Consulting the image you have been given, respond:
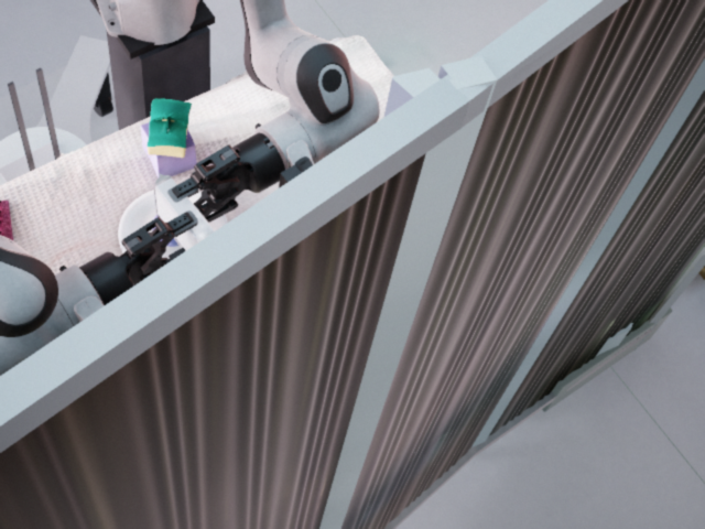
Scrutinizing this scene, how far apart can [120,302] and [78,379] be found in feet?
0.161

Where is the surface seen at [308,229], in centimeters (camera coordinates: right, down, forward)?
(-2.7, -2.2, 71.7)

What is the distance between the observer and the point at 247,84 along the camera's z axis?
80.09 inches

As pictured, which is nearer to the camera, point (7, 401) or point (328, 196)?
point (7, 401)

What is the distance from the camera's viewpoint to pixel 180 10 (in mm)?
2012

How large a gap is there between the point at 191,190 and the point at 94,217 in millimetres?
375

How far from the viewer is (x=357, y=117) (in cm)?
166.1

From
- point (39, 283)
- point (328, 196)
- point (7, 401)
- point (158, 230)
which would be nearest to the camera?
point (7, 401)

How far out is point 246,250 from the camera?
0.678 meters

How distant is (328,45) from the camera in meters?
1.597

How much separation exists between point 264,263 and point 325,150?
0.963 m

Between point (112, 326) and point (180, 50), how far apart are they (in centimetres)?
150.5

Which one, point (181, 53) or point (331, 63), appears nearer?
point (331, 63)

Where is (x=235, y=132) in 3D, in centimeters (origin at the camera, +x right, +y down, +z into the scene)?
(-20.1, -22.6, 198.4)

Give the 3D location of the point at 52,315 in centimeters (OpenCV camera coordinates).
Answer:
(-38.0, 6.5, 146.2)

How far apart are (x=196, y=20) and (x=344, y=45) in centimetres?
26.9

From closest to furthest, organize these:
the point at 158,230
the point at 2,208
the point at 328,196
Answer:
the point at 328,196 < the point at 158,230 < the point at 2,208

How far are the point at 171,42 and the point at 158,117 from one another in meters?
0.242

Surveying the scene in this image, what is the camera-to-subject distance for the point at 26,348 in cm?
144.9

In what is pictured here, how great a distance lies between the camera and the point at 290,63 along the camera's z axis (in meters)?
1.596

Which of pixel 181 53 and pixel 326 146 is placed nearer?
pixel 326 146

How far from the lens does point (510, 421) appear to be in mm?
2464

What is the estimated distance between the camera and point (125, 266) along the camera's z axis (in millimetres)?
1505
